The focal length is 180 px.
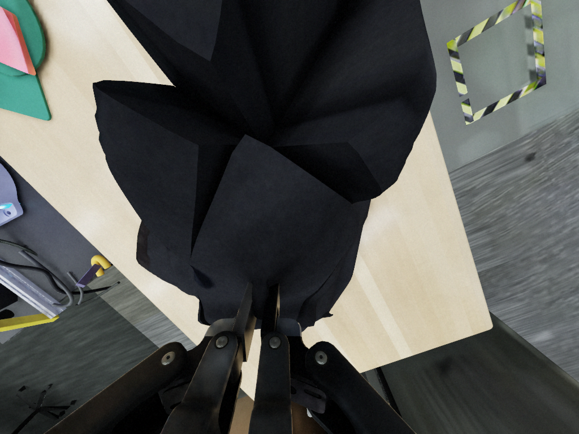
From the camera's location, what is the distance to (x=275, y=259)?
101 mm

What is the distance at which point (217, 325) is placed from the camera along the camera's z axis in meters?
0.086

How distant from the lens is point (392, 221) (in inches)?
11.81

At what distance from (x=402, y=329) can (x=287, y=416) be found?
0.451 meters

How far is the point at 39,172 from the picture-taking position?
0.285 m

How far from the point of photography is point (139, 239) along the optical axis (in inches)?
11.05

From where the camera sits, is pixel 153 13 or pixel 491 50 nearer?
pixel 153 13

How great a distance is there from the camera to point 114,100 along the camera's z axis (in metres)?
0.053

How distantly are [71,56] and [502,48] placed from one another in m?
1.890

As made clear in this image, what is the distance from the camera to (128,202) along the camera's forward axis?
0.977 ft

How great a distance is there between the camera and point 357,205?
0.256 metres

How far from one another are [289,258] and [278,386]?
0.183 ft

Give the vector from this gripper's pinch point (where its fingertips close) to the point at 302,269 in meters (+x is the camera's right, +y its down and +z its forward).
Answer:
(0.026, -0.015, -0.001)

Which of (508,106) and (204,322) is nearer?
(204,322)

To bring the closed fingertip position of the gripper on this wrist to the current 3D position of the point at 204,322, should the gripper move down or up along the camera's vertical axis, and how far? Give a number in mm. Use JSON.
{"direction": "down", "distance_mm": 57}

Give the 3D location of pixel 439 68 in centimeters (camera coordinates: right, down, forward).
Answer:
(90.2, -89.6, 105.8)

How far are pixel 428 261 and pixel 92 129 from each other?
0.595m

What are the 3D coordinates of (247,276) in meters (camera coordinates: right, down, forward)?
(-0.026, 0.037, 0.110)

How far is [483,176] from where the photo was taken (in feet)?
4.158

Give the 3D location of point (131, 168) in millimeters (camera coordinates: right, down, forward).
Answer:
(-65, -20, 72)

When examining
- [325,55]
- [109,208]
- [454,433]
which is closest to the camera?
[325,55]

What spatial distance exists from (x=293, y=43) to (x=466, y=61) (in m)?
1.662

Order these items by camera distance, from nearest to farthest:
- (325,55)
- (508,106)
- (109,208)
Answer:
(325,55) < (109,208) < (508,106)

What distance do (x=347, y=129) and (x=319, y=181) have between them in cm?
2.5

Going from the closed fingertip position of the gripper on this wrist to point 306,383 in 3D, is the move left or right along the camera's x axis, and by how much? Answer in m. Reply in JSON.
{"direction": "right", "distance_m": 0.023}

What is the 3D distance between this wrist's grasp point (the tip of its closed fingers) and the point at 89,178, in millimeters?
370

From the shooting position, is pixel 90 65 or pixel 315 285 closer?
pixel 315 285
